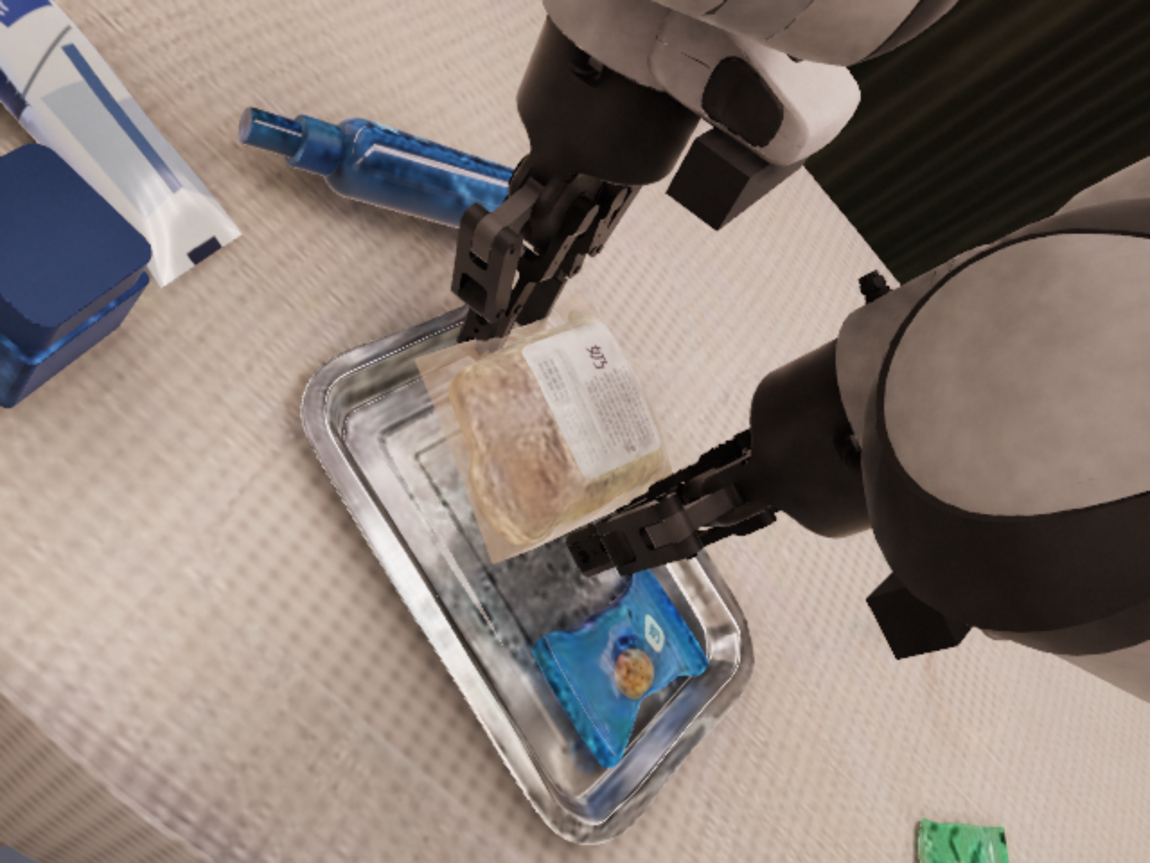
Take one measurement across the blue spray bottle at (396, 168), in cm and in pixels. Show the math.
True size ~ 4.0 cm
Endpoints: (385, 208), (407, 133)
Size in pixels = sqrt((407 - 385)**2 + (208 - 133)**2) = 78 px
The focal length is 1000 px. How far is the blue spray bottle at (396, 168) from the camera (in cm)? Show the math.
Distance = focal length * true size / size in pixels = 1000 * 4.0 / 78 = 51.3 cm
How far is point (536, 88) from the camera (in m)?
0.40
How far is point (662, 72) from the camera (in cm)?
36.5
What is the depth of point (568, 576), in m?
0.52
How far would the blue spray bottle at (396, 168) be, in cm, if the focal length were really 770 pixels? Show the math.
Distance = focal length * true size / size in pixels = 770 * 4.0 / 78 = 39.5 cm
